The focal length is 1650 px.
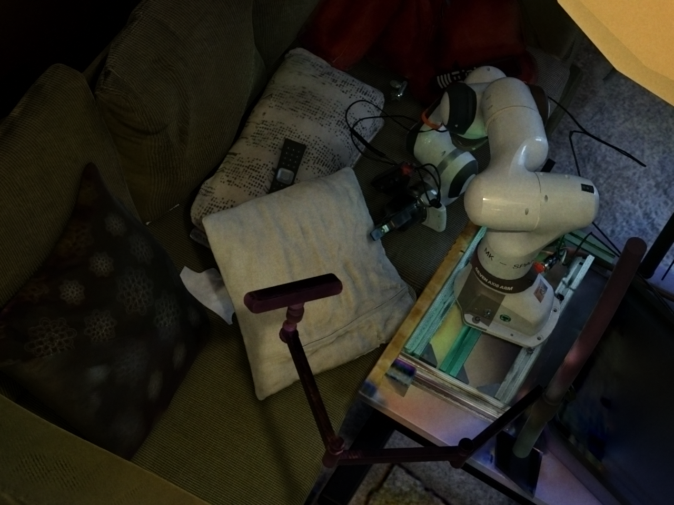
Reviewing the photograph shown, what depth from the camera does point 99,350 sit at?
326.8cm

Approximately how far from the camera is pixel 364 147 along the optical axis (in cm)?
391.2

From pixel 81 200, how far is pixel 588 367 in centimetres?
107.2

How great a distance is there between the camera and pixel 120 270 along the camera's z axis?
3.326 meters

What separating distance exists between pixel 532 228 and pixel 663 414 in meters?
0.442

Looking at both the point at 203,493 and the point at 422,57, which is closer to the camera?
the point at 203,493

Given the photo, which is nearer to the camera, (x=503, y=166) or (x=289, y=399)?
(x=503, y=166)

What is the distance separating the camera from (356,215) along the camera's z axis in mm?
3607

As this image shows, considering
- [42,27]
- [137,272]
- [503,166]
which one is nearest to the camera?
[503,166]

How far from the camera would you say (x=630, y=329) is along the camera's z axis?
3.218 metres

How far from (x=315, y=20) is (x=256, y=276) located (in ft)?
2.829

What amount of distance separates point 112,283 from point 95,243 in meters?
0.088

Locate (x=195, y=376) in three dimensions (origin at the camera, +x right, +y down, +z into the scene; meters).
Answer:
(-0.306, 0.268, 3.543)

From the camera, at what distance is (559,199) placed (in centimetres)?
304.2

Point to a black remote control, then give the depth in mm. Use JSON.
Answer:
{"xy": [291, 148], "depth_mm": 3677}

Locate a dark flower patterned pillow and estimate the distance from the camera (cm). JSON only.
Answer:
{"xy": [126, 345], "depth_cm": 331.9}

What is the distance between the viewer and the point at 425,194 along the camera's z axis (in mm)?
3711

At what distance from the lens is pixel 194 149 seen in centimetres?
362.4

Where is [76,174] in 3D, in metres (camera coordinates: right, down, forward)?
(-0.534, -0.159, 3.370)
